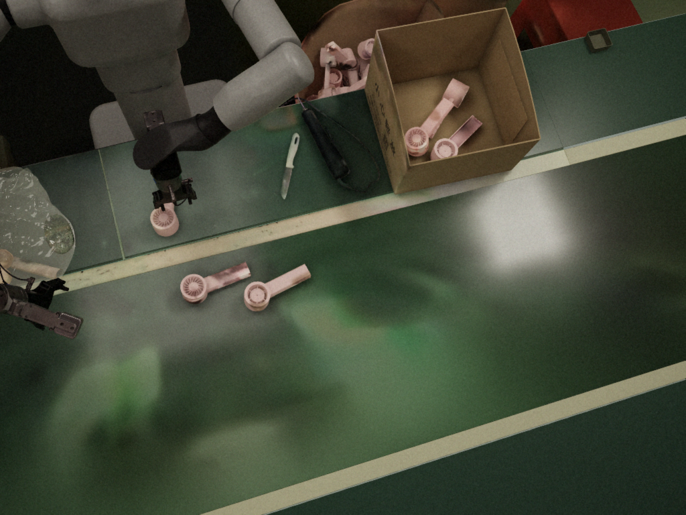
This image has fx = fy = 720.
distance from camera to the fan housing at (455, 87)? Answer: Roughly 1.8 metres.
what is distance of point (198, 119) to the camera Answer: Roughly 1.4 metres.
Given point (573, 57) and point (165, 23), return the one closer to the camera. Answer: Point (165, 23).
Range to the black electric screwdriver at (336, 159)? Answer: Roughly 1.8 metres.
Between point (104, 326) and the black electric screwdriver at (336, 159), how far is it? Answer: Roughly 0.7 metres.
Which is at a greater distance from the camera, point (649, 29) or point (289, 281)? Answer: Point (649, 29).
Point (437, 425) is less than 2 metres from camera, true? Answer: Yes.
